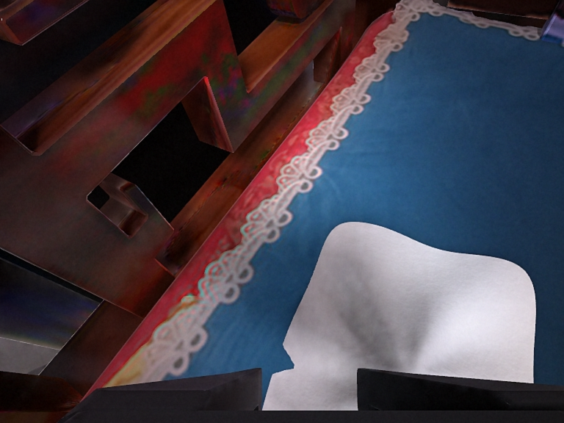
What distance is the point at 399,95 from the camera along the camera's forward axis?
0.966 feet

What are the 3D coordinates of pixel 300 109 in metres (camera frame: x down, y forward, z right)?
(-0.115, 0.351, 0.021)

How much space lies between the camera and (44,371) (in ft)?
0.76

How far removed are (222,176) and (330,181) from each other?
0.12 meters

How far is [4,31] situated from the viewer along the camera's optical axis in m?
0.10

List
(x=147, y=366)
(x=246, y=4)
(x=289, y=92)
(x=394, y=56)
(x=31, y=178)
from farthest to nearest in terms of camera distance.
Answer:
(x=246, y=4), (x=289, y=92), (x=394, y=56), (x=147, y=366), (x=31, y=178)

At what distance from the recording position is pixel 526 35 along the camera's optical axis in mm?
318

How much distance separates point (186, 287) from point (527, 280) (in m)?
0.22

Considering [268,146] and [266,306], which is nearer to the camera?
[266,306]

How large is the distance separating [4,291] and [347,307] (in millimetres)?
332

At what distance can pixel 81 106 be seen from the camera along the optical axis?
131mm

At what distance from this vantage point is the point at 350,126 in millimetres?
281

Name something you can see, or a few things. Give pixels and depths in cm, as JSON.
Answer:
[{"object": "brown wooden furniture", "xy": [60, 223], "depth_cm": 13.9}]

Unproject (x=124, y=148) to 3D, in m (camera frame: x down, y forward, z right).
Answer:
(-0.031, 0.151, -0.077)

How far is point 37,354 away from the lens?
0.62 m

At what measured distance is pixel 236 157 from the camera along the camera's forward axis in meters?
0.32

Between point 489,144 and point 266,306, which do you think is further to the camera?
point 489,144

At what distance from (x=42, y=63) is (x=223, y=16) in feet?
0.61
